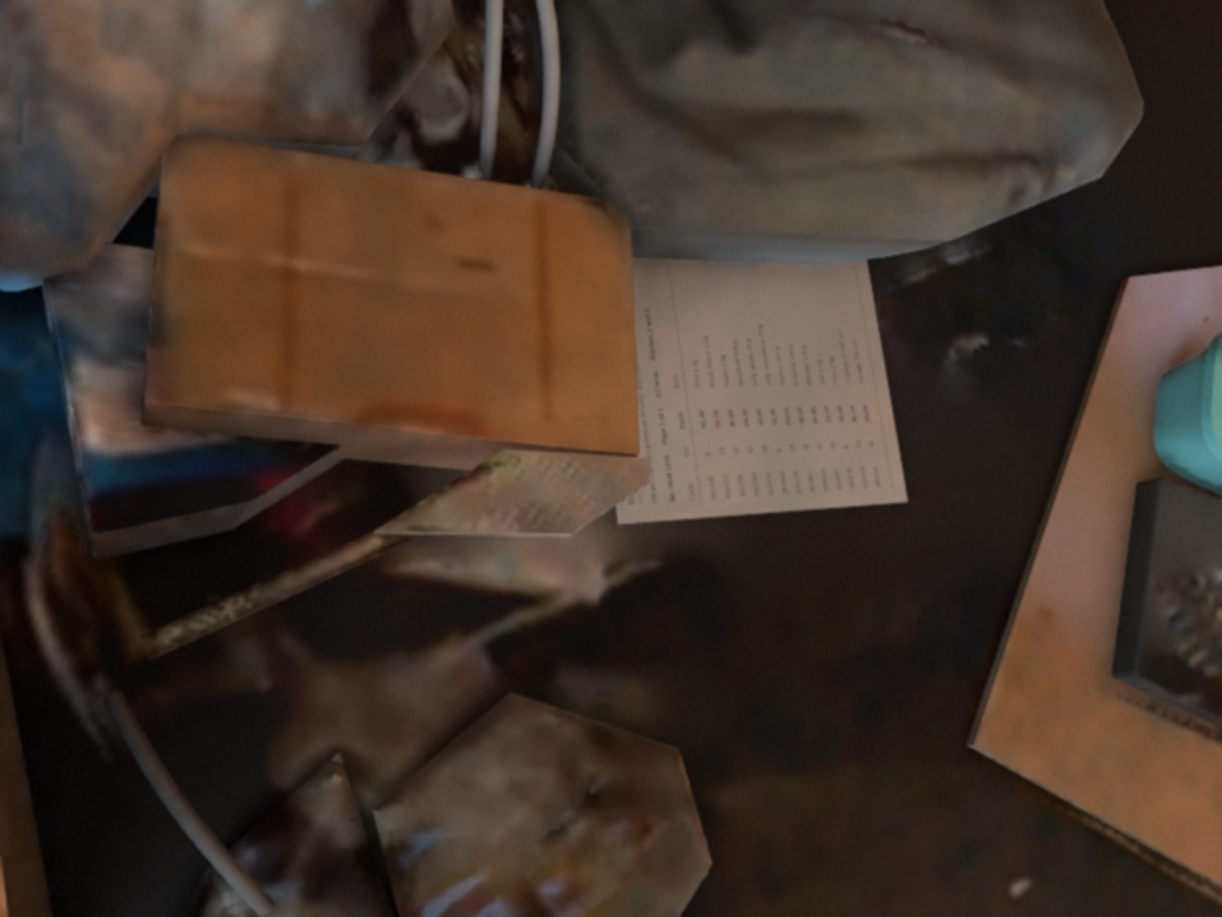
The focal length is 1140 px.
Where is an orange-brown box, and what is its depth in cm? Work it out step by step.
Position in the image: (454, 339)
Edges: (149, 311), (637, 389)
Apparent size = √((637 − 149)² + (389 − 311)²) = 494 px
Actual size ≈ 16.1 cm
Depth = focal length × actual size / apparent size = 1140 × 16.1 / 494 = 37.2 cm
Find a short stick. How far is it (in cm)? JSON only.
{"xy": [261, 594], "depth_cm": 34.7}
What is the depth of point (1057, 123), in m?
0.489
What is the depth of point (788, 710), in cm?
51.4
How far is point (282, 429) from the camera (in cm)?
36.5
